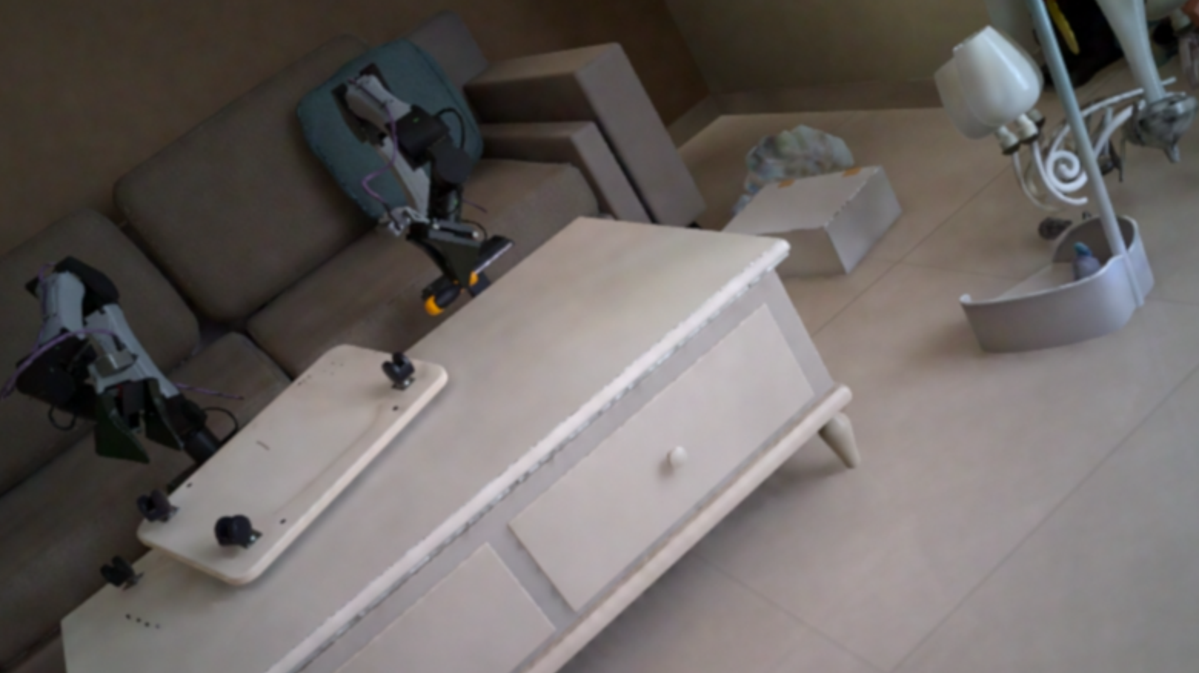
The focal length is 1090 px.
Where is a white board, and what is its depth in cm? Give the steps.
Location: (229, 510)
Endpoints: (172, 556), (424, 362)
Size in the image = √((424 - 172)² + (556 - 362)²) = 318 px
Actual size ≈ 49.6 cm
Depth = focal length × actual size / size in the image = 1090 × 49.6 / 318 = 170.0 cm
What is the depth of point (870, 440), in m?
1.873
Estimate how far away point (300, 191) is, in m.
2.845
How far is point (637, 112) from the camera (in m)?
2.549
